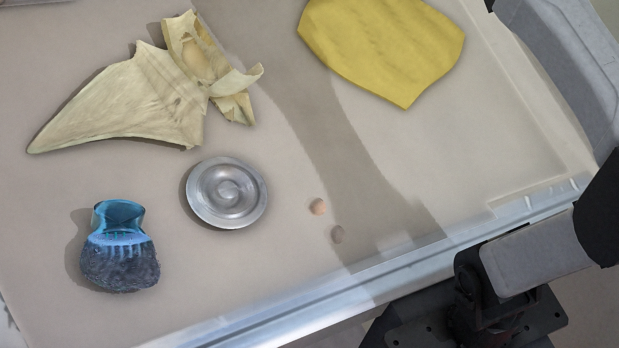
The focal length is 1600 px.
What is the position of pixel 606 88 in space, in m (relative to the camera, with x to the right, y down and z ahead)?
(0.241, -0.070, 1.302)

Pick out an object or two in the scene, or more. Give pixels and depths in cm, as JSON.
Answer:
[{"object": "pale yellow towel", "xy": [130, 96], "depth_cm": 171.8}, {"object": "yellow cleaning cloth", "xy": [367, 38], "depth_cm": 180.4}, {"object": "blue brush", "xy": [105, 252], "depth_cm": 157.0}, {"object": "round steel cap", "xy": [235, 195], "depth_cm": 166.8}]

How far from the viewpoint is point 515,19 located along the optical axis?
4.468ft

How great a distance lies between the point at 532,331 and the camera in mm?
1685

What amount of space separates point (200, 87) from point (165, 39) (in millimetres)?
71

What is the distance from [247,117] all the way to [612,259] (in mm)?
532

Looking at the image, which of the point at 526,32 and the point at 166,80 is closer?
the point at 526,32

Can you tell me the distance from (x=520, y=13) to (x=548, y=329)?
457 mm

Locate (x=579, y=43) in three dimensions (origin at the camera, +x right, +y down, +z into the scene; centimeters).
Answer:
(22.2, -10.8, 132.0)

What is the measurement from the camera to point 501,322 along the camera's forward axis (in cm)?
161.0

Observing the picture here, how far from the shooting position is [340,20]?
1807mm

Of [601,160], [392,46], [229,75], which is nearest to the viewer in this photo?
[601,160]

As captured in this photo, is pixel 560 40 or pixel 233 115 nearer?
pixel 560 40

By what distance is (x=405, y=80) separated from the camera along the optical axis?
5.899 ft

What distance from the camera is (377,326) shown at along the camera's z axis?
67.72 inches

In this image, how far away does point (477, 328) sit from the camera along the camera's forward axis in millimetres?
1590

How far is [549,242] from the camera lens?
4.743ft

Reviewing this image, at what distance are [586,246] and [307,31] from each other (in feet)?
1.825
